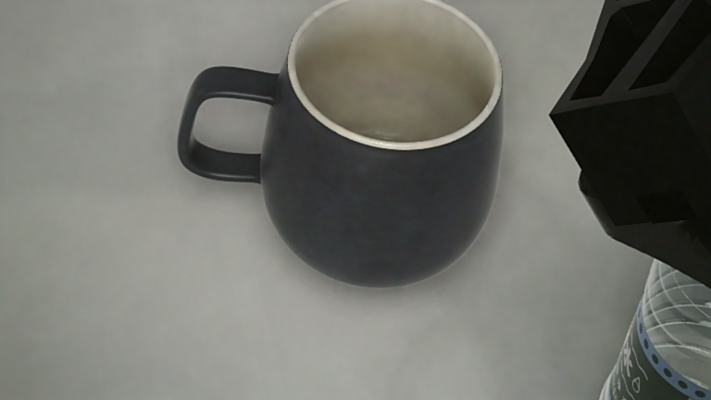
The camera depth at the point at [79, 236] is 64 cm.
The estimated depth of the dark blue mug located at [354, 83] from the camera is 65 cm.
The distance from the camera to the point at [336, 295] is 63 cm.
The estimated depth of the point at [601, 352] from the camera is 62 cm.
Going straight from the point at [336, 295] to the dark blue mug located at [354, 83] covers 9 cm.
From where the picture was taken, the point at [210, 267] is about 63 cm away.
The camera is separated from the point at [276, 373] by 60 cm.
The distance of the point at [601, 352] from the point at [276, 373] is about 13 cm.
